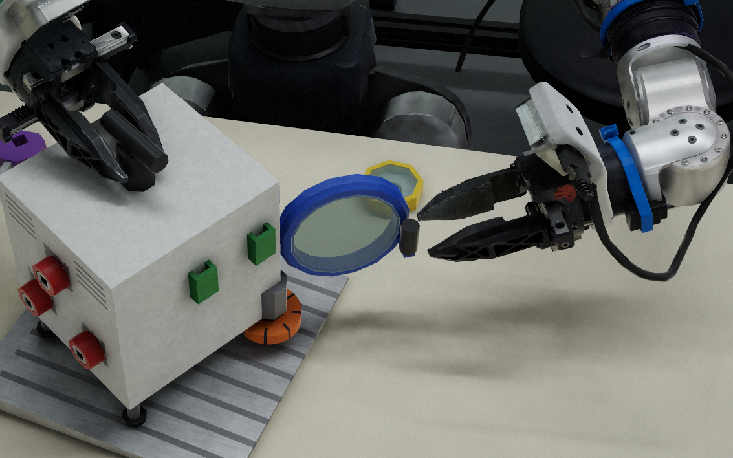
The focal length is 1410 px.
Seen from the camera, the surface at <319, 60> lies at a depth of 50.7in.
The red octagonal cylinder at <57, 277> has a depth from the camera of 34.3in.
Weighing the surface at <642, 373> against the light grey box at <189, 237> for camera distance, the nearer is the light grey box at <189, 237>.
